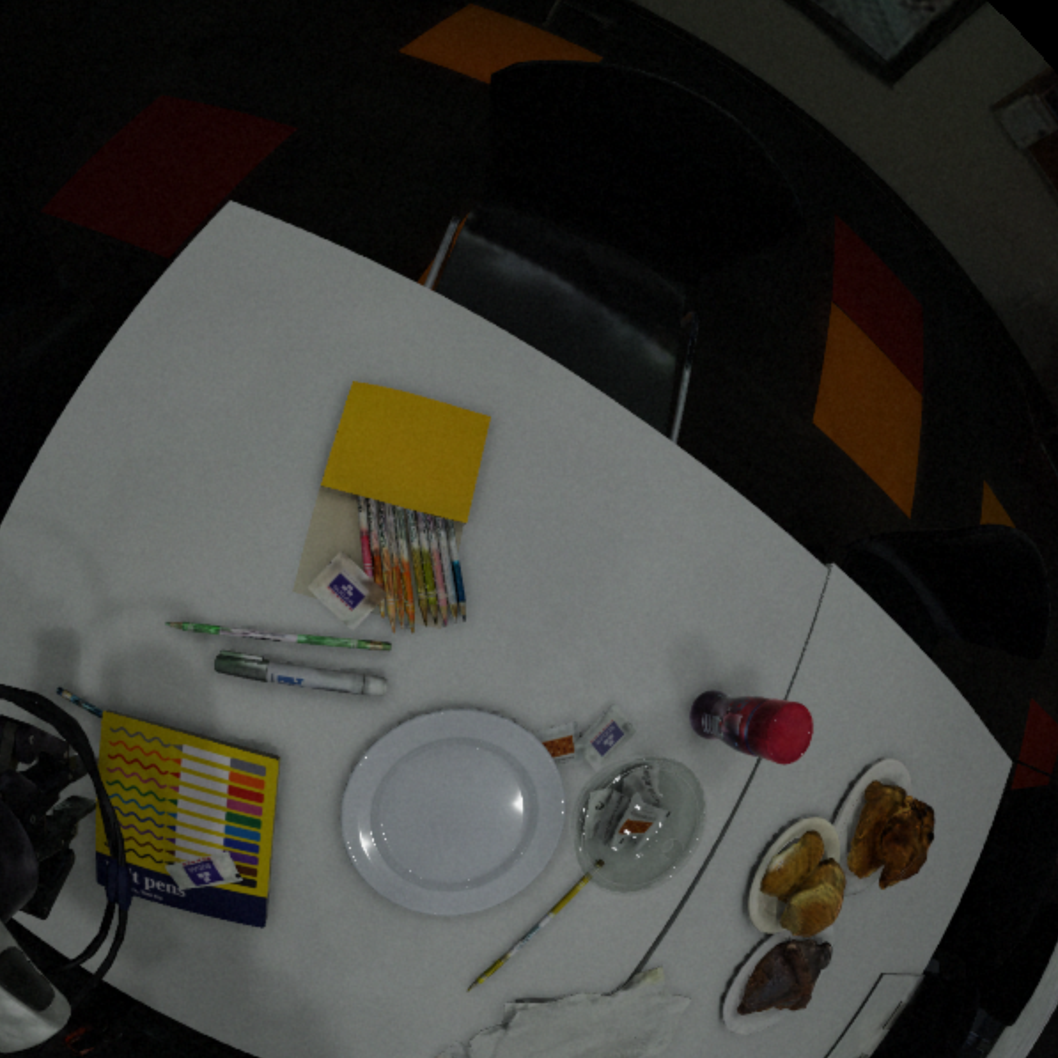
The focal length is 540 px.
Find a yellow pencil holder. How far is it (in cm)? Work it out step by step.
Pixel: (419, 449)
Edge pixels: (321, 484), (466, 523)
Size in the image = √((466 - 321)² + (523 - 484)²) = 150 px
Physical size ≈ 11.9 cm
Depth = focal length · physical size / size in the image = 540 · 11.9 / 150 = 42.8 cm
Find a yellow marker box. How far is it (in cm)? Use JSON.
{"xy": [183, 771], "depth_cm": 37.2}
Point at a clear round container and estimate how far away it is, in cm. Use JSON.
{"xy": [660, 812], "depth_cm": 36.6}
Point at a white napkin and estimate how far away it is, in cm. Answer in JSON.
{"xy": [583, 1041], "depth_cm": 42.5}
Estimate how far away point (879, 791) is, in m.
0.484
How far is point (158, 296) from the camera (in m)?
0.408
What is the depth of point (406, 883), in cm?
40.6
